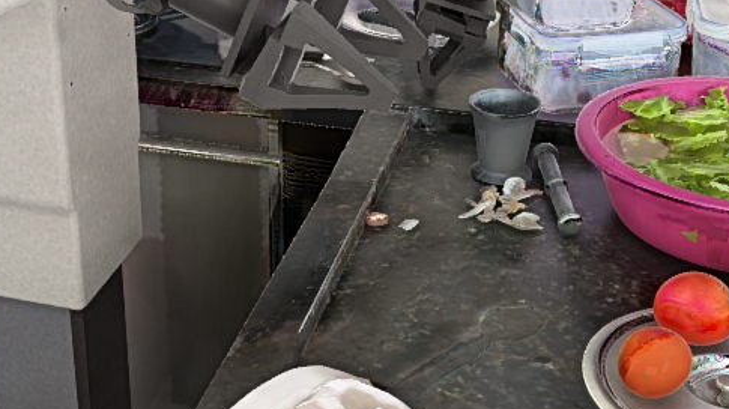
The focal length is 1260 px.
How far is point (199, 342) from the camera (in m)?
1.69
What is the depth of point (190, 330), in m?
1.68
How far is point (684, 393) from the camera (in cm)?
98.5
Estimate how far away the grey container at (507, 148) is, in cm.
135.7
